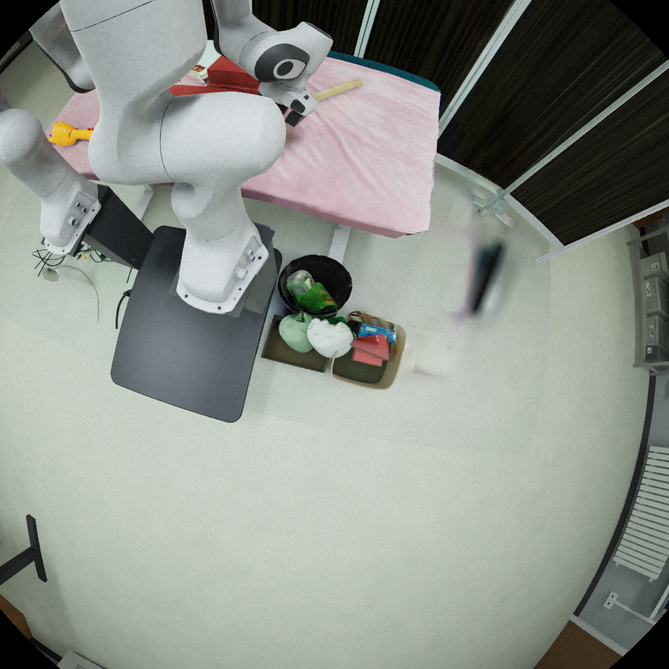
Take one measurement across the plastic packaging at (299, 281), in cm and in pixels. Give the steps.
True size ≈ 10.3 cm
Edges: (287, 288), (311, 276)
Size in pixels = sqrt((311 - 287)^2 + (288 - 276)^2) = 27 px
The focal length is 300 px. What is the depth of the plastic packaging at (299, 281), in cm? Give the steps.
Depth = focal length * true size / size in pixels = 300 * 10.3 / 27 = 114.4 cm
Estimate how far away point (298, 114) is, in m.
0.487
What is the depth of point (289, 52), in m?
0.325
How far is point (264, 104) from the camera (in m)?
0.237
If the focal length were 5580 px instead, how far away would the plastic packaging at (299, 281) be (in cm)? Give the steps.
Depth = focal length * true size / size in pixels = 5580 * 10.3 / 27 = 2128.7 cm
